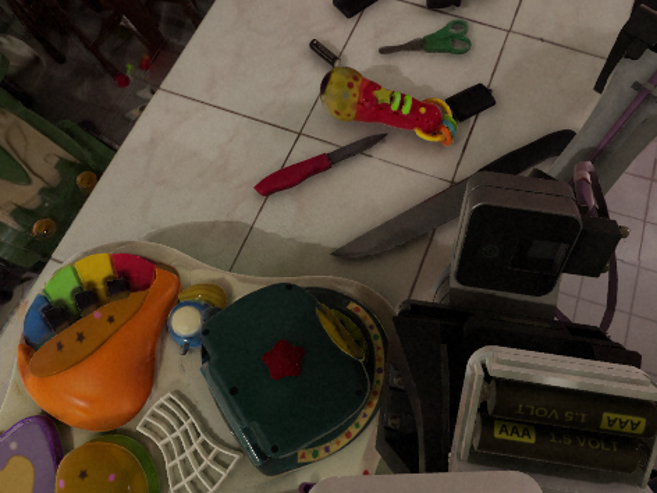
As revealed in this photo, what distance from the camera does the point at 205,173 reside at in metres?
0.563

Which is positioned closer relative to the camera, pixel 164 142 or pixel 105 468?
pixel 105 468

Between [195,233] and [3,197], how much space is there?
1.473 meters

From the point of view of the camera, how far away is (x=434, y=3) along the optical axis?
59.8 centimetres

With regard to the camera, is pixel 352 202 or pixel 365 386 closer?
pixel 365 386

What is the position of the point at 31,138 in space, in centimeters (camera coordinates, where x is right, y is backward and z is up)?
(-101.9, -173.0, 36.1)

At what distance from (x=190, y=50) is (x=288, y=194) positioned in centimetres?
26.6

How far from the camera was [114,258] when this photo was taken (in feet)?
1.432

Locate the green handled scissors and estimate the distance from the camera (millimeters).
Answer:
(441, 45), 577 millimeters

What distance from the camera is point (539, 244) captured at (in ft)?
0.513

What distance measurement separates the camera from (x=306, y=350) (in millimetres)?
326

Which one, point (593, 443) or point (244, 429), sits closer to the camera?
point (593, 443)

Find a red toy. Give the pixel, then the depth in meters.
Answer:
(425,117), 0.507 meters

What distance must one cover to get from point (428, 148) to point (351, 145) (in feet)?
0.317

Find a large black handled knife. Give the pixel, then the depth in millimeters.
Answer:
(415, 220), 482 millimeters

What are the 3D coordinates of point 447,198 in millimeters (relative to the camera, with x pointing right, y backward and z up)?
(144, -486, 56)

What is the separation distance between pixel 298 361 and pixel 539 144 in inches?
15.40

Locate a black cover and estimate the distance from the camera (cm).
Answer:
(462,109), 53.4 cm

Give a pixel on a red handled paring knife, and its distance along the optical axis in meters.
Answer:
[315, 163], 0.530 meters

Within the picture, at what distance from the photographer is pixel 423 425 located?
0.420ft

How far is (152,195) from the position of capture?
0.562 metres

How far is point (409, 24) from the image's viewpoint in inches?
23.97
